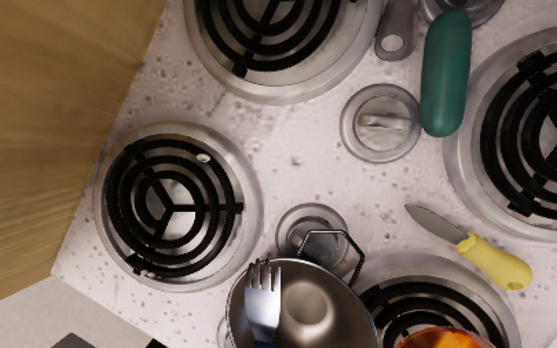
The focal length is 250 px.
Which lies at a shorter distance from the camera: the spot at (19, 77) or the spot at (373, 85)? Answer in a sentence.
Measured from the camera, the closer of the spot at (19, 77) and the spot at (373, 85) is the spot at (19, 77).
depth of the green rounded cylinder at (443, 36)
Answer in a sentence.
The depth at the green rounded cylinder at (443, 36) is 149 mm.
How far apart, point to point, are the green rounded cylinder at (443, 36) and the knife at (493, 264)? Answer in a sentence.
The real-world distance between the green rounded cylinder at (443, 36) and the knife at (493, 264) is approximately 142 mm.
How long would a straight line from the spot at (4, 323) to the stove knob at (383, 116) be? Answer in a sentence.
The distance from the spot at (4, 323) to the stove knob at (383, 116) is 1512 mm.
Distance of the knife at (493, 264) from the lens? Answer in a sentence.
The z-distance from the camera to the knife at (493, 264) is 162 mm.
